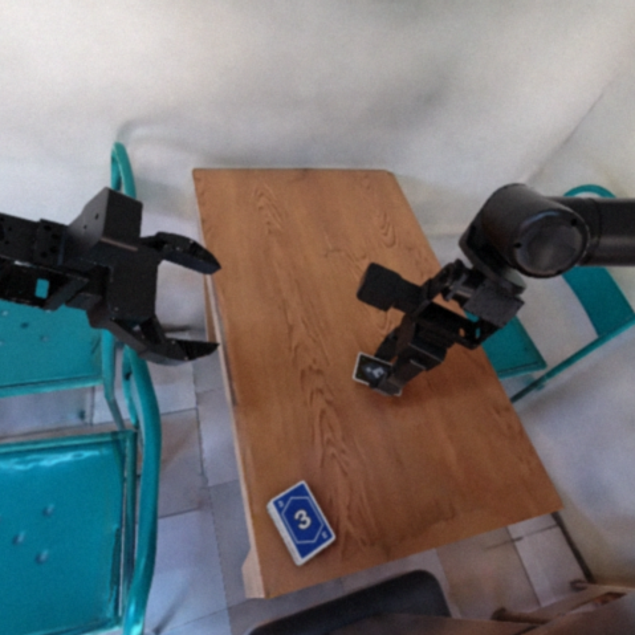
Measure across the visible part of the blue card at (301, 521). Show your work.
Physical span ≈ 5.2 cm
Edge pixels: (285, 530), (320, 511)
Span in pixels = √((320 − 285)² + (530 − 511)²) = 40 px
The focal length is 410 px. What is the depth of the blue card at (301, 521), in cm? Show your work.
Distance from the camera = focal length × physical span / span in pixels = 410 × 5.2 / 40 = 53.3 cm
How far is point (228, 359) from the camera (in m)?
0.676
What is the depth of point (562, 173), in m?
1.171
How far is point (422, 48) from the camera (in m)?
0.830
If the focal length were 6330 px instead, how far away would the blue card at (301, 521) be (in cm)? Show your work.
Distance from the camera = focal length × physical span / span in pixels = 6330 × 5.2 / 40 = 822.9 cm
